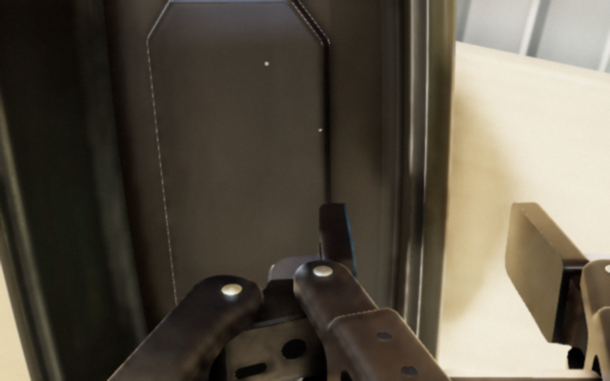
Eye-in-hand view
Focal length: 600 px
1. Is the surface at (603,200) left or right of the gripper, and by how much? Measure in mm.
57 mm right.
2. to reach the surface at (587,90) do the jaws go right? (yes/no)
Yes.
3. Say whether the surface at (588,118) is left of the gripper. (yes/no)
No.
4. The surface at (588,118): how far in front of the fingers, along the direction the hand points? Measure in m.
About 0.017 m.
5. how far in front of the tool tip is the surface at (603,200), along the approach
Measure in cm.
About 1.5 cm.
